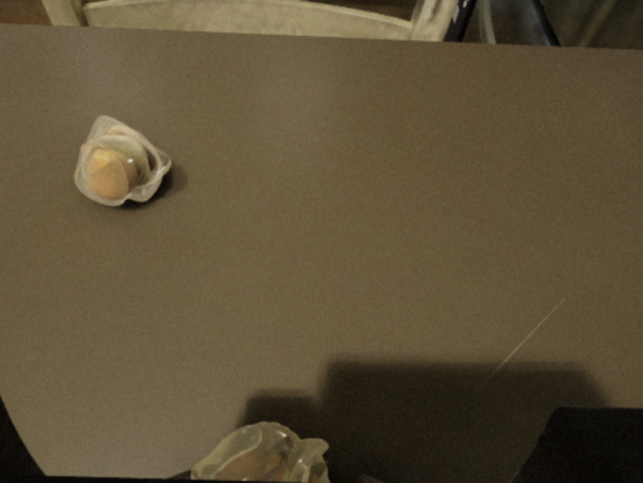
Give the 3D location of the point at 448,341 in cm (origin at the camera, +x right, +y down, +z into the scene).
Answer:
(5.2, 4.1, 18.3)

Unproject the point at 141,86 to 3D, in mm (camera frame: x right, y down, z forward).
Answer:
(-114, -97, 263)

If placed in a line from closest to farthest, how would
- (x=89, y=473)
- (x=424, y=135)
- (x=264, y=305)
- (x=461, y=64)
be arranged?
(x=89, y=473) < (x=264, y=305) < (x=424, y=135) < (x=461, y=64)

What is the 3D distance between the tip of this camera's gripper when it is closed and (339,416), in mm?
33

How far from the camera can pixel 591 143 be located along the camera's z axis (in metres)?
0.258

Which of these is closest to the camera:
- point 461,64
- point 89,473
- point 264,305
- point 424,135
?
point 89,473

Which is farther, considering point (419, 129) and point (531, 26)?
point (531, 26)

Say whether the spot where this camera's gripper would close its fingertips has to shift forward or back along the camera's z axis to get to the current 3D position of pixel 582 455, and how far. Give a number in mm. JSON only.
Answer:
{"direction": "back", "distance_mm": 97}

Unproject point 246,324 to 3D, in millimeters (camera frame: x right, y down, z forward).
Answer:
(-32, 35, 180)

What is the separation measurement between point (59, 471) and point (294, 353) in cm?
9.3

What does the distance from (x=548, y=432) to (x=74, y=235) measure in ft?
0.680

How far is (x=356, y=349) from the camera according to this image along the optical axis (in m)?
0.178

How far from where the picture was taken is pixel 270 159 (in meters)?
0.235

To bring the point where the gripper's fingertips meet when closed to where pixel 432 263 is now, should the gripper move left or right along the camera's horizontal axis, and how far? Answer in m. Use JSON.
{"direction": "right", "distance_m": 0.066}

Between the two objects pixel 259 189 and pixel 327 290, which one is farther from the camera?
pixel 259 189

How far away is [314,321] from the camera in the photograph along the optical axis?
0.183 metres

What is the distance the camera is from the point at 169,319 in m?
0.178

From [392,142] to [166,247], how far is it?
0.449 feet

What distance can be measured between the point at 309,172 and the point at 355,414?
0.405 ft

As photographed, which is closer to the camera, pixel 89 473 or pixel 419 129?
pixel 89 473

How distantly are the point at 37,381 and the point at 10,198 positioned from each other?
0.335 ft

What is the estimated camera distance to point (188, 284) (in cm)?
18.8

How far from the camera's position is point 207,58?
0.283 meters

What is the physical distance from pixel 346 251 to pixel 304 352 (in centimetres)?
5.4

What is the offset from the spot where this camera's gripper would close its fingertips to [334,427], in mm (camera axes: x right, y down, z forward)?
(19, -12, 17)

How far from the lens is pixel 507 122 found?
26.5cm

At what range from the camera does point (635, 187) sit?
24.1 cm
